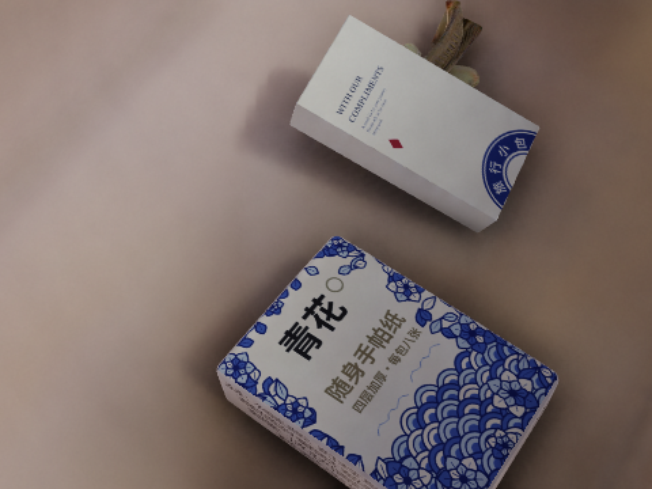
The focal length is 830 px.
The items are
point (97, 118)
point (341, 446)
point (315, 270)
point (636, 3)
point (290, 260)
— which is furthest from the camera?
point (636, 3)

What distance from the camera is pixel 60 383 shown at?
189 millimetres

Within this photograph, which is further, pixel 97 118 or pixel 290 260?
pixel 97 118

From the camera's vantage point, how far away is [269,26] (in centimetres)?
25.1

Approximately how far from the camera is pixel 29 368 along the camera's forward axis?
0.190m

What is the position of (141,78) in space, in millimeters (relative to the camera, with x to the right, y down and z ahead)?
(-53, -48, 239)

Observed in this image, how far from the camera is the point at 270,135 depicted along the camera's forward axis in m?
0.229

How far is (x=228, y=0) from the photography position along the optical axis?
0.257 metres

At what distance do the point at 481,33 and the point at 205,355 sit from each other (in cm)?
13.1

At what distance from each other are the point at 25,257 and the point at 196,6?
9.6cm

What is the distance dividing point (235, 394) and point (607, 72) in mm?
148

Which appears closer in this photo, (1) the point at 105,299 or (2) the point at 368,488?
(2) the point at 368,488

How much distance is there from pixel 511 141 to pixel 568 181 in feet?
0.086

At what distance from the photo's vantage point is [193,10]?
0.253 m

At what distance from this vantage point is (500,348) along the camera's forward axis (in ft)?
0.576

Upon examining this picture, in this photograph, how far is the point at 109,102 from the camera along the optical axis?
0.765 feet

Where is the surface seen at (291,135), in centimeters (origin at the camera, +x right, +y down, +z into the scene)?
(-1.0, -3.0, 22.9)

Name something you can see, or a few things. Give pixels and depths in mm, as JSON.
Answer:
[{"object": "small white box", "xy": [421, 109], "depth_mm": 204}]
